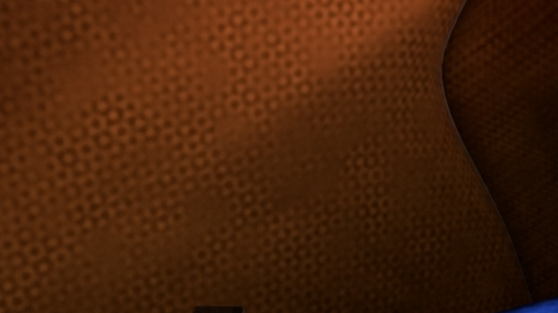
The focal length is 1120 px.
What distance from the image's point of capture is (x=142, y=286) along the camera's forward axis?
446 mm

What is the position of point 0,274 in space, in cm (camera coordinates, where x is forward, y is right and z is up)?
(42.0, -10.2, -4.4)

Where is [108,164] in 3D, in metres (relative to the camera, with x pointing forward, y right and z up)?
(0.423, -0.063, -0.003)

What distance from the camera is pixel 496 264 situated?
0.530 metres

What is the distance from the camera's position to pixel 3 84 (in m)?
0.399

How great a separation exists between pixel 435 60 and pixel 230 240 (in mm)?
117

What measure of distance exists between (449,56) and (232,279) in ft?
0.450

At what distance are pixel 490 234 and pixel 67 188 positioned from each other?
20.8 cm

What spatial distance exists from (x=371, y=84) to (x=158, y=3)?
0.099 m

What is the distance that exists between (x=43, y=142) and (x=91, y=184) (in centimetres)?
2.5

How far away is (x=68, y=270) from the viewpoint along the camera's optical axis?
430 mm

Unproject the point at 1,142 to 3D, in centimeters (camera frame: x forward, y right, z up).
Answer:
(40.5, -9.8, 0.5)

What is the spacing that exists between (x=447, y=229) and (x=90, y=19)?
19.4cm

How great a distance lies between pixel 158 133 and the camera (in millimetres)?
427

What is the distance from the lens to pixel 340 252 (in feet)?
1.577

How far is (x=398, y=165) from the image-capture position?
0.482 m

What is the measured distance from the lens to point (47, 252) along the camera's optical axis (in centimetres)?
42.5

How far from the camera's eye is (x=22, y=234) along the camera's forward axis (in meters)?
0.418
